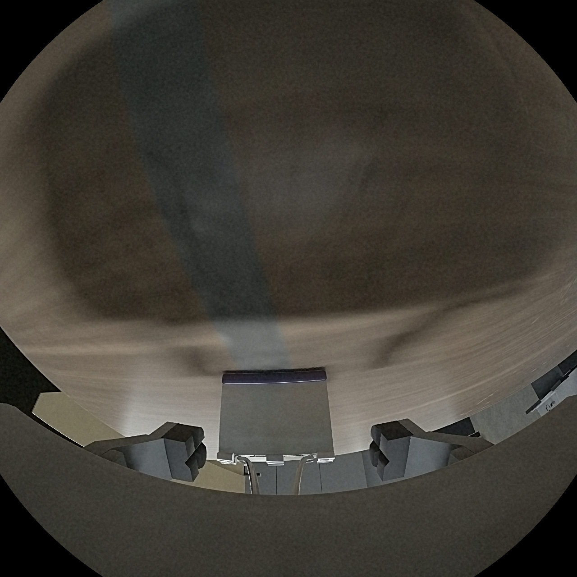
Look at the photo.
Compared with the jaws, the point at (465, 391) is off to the right.
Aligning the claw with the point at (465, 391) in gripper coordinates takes 14.2 cm right and 1.3 cm down.
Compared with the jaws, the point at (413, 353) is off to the right.
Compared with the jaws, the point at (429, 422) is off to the right.
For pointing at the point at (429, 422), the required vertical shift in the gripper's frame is down.
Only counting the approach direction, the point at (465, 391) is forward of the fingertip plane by 6.6 cm.
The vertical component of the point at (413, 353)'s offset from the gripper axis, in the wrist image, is 3.3 cm up.
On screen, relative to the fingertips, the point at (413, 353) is higher.
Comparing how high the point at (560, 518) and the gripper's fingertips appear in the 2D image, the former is lower.
